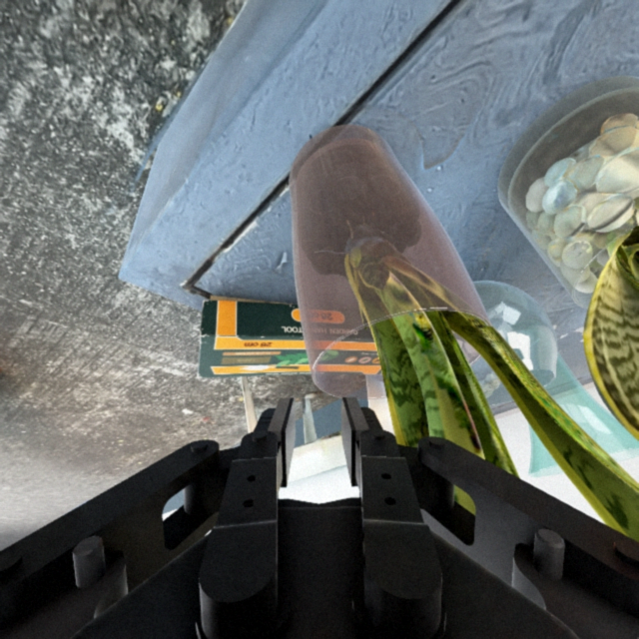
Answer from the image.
Prompt: Determine if the end effector, advanced 2in along its pointing direction, would still be short of the pinkish-brown glass vase at pixel (347, 271).
A) Yes B) No
Response: B

Prompt: From the wrist cam's point of view, where is the pinkish-brown glass vase at pixel (347, 271) relative to the gripper's aim, horizontally and vertically?
A) right by 1in, up by 3in B) right by 1in, down by 3in
Response: A

Prompt: How far must I translate sideways so my jaws align with point (494, 261)?
A) right by 9in B) left by 9in
Response: A

